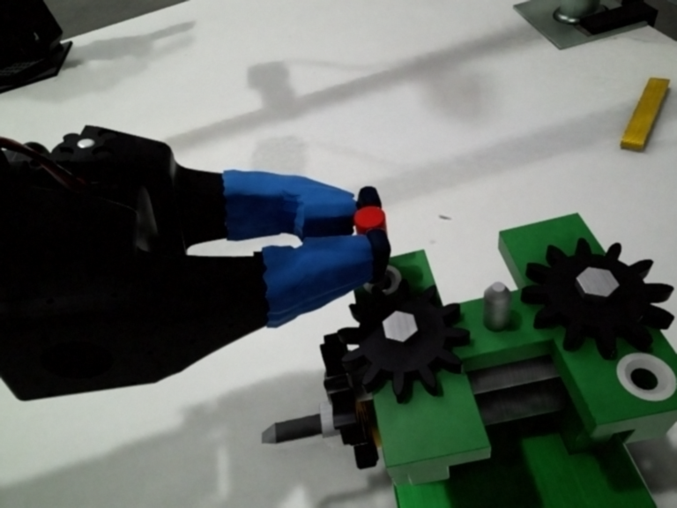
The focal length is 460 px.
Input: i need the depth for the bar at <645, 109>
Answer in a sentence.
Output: Relative to the camera, the bar at <645, 109> sits at a depth of 316 mm.
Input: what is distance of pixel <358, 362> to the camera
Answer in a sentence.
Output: Pixel <358, 362> appears at a camera distance of 142 mm.
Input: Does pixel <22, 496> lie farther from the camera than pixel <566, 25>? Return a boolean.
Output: False
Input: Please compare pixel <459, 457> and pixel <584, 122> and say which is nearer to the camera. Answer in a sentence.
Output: When pixel <459, 457> and pixel <584, 122> are compared by distance to the camera, the closer is pixel <459, 457>.
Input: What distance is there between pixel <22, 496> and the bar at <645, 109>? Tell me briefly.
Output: Straight-line distance, pixel <22, 496> to the bar at <645, 109>: 447 mm.
